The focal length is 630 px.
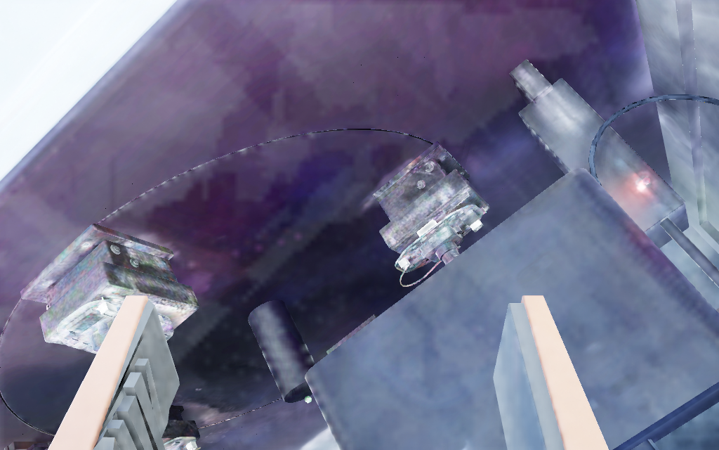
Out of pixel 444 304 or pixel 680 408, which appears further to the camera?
pixel 444 304

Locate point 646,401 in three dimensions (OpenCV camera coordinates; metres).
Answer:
(0.119, 0.073, 0.262)

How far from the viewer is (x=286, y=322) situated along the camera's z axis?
46.8 centimetres

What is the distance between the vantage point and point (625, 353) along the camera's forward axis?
0.888ft

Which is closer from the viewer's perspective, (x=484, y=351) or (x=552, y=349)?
(x=552, y=349)

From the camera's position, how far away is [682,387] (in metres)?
0.257

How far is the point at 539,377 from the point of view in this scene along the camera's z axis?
11.6cm

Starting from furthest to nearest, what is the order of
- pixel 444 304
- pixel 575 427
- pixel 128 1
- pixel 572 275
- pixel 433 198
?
1. pixel 433 198
2. pixel 444 304
3. pixel 572 275
4. pixel 128 1
5. pixel 575 427

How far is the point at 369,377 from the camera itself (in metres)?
0.322

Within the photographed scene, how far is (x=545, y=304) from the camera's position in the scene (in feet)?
0.424

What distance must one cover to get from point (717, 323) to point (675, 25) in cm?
20.2

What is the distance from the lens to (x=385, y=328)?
0.326m

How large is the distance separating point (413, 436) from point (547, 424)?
0.673 feet

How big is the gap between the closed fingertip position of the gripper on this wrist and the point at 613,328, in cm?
18.0

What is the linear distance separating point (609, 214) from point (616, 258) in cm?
2.1

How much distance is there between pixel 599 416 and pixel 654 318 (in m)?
0.048

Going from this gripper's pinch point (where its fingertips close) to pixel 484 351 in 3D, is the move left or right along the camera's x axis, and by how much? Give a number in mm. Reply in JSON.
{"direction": "right", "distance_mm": 64}

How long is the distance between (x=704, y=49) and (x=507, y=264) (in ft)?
0.692

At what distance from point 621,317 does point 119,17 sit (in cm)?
24.2

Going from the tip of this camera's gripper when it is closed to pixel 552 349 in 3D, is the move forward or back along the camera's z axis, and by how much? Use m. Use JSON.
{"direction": "back", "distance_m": 0.019}

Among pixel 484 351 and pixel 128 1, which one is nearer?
pixel 128 1

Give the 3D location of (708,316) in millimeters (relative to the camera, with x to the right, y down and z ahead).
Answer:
(145, 38, 263)

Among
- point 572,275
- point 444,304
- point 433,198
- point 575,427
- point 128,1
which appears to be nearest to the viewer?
point 575,427

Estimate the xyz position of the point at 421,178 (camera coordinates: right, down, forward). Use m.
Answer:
(0.042, -0.031, 0.424)

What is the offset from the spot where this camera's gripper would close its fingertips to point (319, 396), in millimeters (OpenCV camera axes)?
(-16, 65, 194)

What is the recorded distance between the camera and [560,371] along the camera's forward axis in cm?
11.6

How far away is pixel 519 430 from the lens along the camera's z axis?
0.123 m
